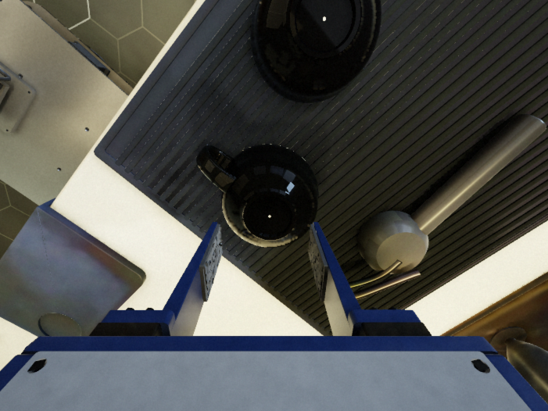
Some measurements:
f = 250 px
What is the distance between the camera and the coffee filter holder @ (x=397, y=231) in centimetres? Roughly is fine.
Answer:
Approx. 26 centimetres.
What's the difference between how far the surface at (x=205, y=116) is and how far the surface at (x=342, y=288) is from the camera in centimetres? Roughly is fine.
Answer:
Approx. 12 centimetres.
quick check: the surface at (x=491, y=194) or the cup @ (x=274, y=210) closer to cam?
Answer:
The cup @ (x=274, y=210).
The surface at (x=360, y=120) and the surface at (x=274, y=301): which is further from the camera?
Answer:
The surface at (x=274, y=301).
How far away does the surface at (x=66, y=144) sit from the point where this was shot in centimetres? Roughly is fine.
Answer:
Approx. 76 centimetres.
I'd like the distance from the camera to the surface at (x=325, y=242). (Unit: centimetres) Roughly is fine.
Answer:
Approx. 16 centimetres.
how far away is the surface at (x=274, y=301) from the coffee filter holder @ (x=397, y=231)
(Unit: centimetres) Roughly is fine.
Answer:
Approx. 19 centimetres.
